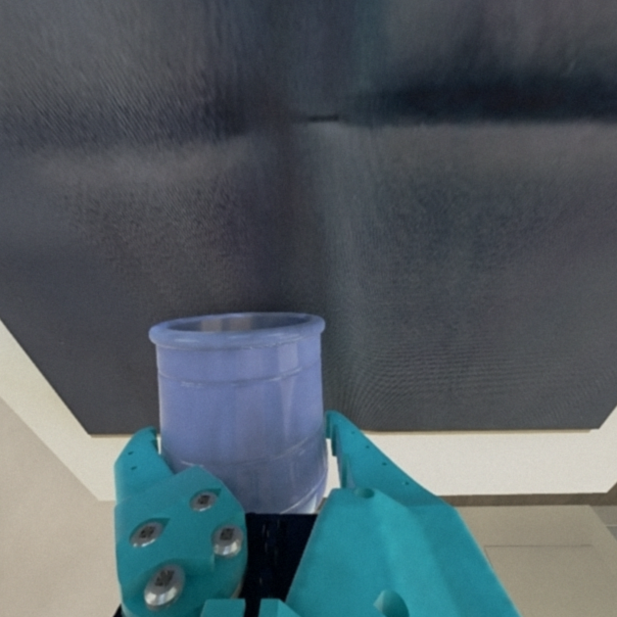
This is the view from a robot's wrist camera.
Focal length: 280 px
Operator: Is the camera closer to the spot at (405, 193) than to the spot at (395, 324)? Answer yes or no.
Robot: Yes.
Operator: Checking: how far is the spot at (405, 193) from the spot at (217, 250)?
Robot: About 93 mm.
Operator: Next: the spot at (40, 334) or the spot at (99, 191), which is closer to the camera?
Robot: The spot at (99, 191).
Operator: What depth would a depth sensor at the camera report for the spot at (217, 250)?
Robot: About 138 mm.
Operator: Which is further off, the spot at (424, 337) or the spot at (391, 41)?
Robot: The spot at (424, 337).
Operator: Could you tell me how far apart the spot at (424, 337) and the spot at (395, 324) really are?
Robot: About 21 mm.
